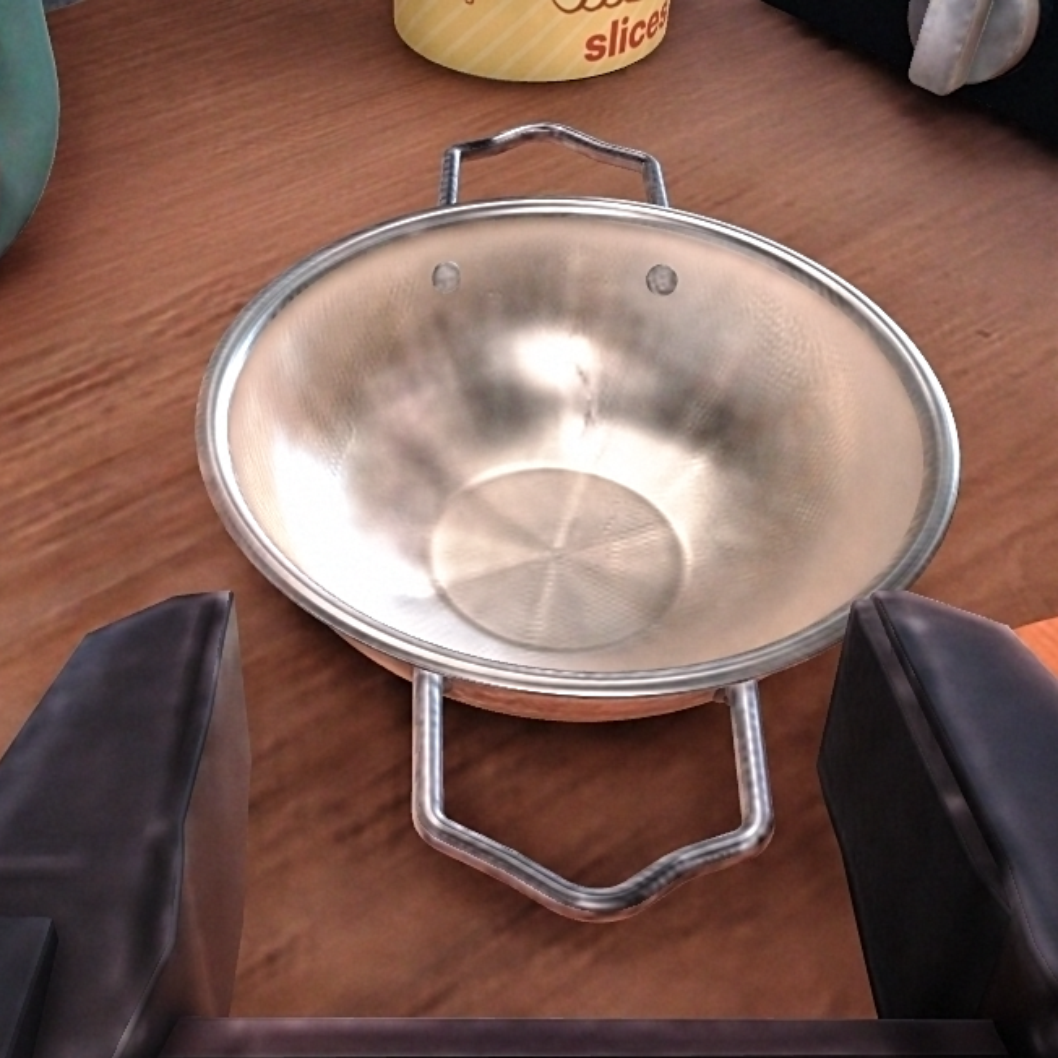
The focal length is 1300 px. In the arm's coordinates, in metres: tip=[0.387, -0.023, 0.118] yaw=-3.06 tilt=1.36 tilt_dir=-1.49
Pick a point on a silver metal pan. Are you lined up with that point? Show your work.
Silver metal pan: at (448, 414)
Where the gripper would land if lowered vertically: (504, 940)
Error right in the picture ≈ -0.006 m
Error up in the picture ≈ 0.088 m
Picture right, in the arm's axes = (cos(yaw), sin(yaw)) = (cos(-3.06), sin(-3.06)) = (-0.997, -0.082)
Picture up, in the arm's axes = (-sin(yaw), cos(yaw)) = (0.082, -0.997)
Move = error right * picture right + error up * picture up = -0.006 * (-0.997, -0.082) + 0.088 * (0.082, -0.997) = (0.013, -0.087) m
New position = tip + move = (0.387, -0.023) + (0.013, -0.087) = (0.400, -0.110) m
Length of the move = sqrt(0.013^2 + (-0.087)^2) = 0.088 m
Lined up (within 0.02 m)? 0.088 >= 0.02, so no
